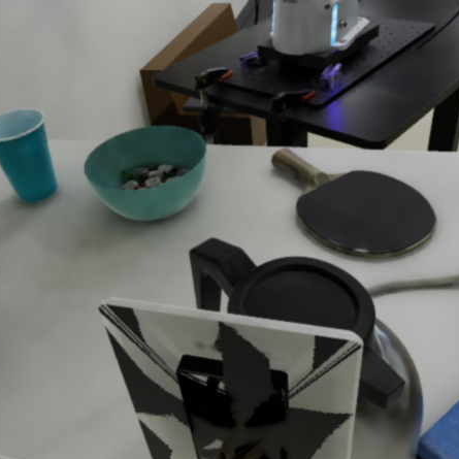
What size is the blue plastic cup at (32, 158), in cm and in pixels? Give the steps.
Actual size ≈ 13.7 cm
Edges: (3, 112), (54, 192)
Size in the image = √((54 − 3)² + (192 − 112)²) = 95 px
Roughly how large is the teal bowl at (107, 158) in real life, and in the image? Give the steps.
Actual size ≈ 16.6 cm
Edges: (84, 173), (204, 173)
Size in the image = 204 − 84 = 120 px
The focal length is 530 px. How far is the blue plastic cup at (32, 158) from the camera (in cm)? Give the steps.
Depth = focal length × actual size ÷ size in the image = 530 × 13.7 ÷ 95 = 76.4 cm
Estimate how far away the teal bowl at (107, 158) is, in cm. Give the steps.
Depth = focal length × actual size ÷ size in the image = 530 × 16.6 ÷ 120 = 73.3 cm
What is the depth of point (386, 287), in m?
0.557
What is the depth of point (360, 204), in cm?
66.3
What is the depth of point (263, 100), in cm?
105.8
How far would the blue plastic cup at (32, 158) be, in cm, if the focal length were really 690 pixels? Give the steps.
Depth = focal length × actual size ÷ size in the image = 690 × 13.7 ÷ 95 = 99.5 cm
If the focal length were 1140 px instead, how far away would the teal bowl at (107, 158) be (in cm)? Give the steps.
Depth = focal length × actual size ÷ size in the image = 1140 × 16.6 ÷ 120 = 157.7 cm
